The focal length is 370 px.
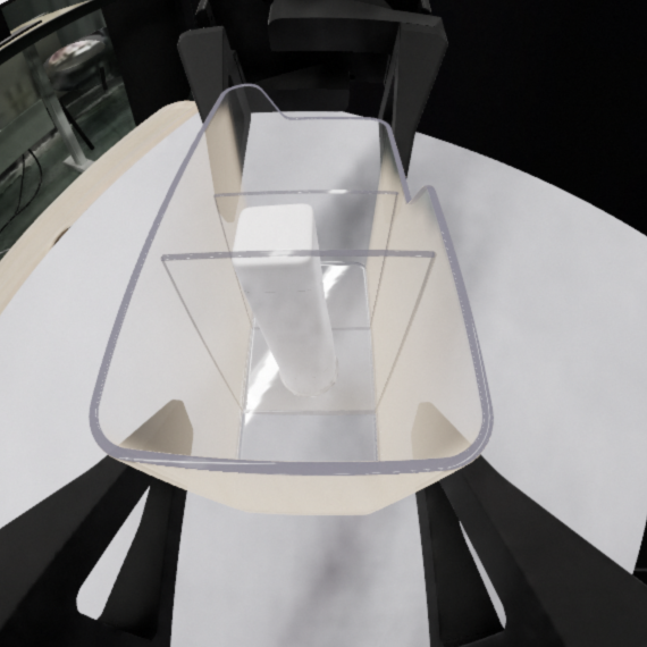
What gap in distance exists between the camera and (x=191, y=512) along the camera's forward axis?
170 mm

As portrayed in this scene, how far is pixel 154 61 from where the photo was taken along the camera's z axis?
0.906 meters

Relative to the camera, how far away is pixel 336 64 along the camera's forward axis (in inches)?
6.22

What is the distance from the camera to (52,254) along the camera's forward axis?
257 millimetres

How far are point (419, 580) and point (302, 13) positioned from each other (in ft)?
0.852

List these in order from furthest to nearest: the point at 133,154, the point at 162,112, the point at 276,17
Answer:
1. the point at 162,112
2. the point at 133,154
3. the point at 276,17

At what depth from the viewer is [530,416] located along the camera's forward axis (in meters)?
0.192

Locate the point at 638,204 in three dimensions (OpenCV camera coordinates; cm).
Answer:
(100.0, -37.2, 84.5)

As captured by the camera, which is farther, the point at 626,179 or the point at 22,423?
the point at 626,179

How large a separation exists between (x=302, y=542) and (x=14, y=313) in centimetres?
27.4

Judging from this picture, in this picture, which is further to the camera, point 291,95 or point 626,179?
point 626,179

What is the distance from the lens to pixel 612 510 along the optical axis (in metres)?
0.159

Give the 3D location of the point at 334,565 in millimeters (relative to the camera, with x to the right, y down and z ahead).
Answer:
(5, 120, 158)

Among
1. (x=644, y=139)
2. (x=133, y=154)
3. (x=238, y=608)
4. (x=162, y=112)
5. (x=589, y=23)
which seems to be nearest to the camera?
(x=238, y=608)

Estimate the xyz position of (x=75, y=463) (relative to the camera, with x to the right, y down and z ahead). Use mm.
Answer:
(-148, 85, 179)

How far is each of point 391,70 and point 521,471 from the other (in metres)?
0.212

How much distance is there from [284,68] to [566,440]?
0.265 meters

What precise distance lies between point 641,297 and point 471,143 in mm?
986

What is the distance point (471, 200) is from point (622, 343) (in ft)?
0.540

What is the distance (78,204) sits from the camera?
0.316 meters

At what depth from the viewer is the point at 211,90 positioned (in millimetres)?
117

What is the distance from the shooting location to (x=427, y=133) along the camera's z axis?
1033 millimetres
